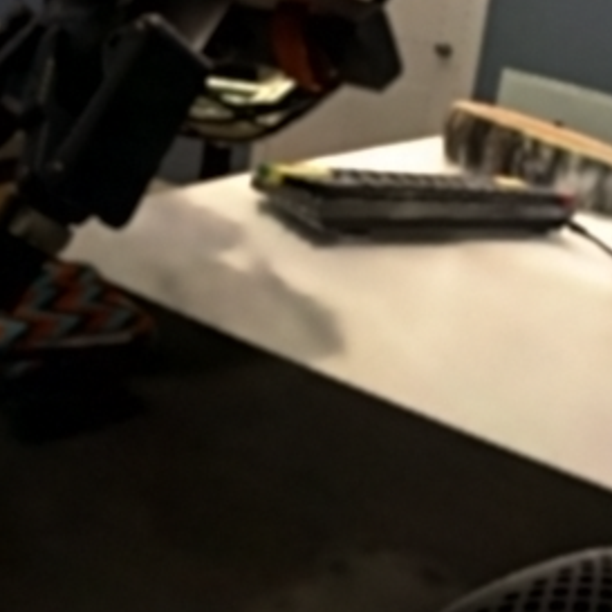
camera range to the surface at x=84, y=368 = 22.1cm
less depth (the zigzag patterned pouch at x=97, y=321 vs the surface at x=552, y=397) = the zigzag patterned pouch at x=97, y=321
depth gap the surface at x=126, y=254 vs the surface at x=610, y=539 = 15.5cm
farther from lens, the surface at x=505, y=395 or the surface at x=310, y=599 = the surface at x=505, y=395
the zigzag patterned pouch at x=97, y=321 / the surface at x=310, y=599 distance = 12.8cm
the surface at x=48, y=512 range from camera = 15.3cm
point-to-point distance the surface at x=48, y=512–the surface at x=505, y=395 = 19.6cm
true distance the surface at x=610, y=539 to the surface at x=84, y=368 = 19.3cm
